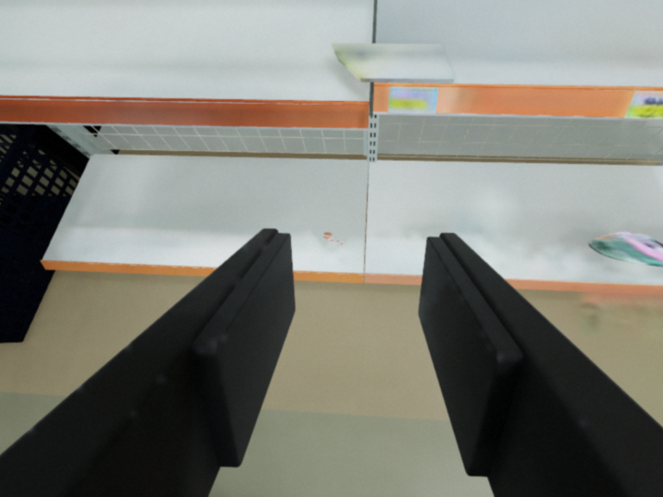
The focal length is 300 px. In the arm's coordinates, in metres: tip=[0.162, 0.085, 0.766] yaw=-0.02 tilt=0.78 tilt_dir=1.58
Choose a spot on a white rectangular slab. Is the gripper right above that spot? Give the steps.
White rectangular slab: pixel (386, 69)
Spot straight below the gripper: (363, 362)
Gap right in the image ≈ 0.022 m
Gap up in the image ≈ 0.296 m
Image right, in the arm's axes = (cos(yaw), sin(yaw)) = (cos(-0.02), sin(-0.02)) = (1.000, -0.020)
Image up, in the arm's axes = (-sin(yaw), cos(yaw)) = (0.020, 1.000)
Move = gap right · image right + gap up · image up = 0.022 · (1.000, -0.020) + 0.296 · (0.020, 1.000) = (0.028, 0.296) m
Goal = tip + move = (0.162, 0.085) + (0.028, 0.296) = (0.190, 0.381) m
Length of the move = √(0.028² + 0.296²) = 0.297 m
Lined up (within 0.02 m)? 0.297 ≥ 0.02, so no
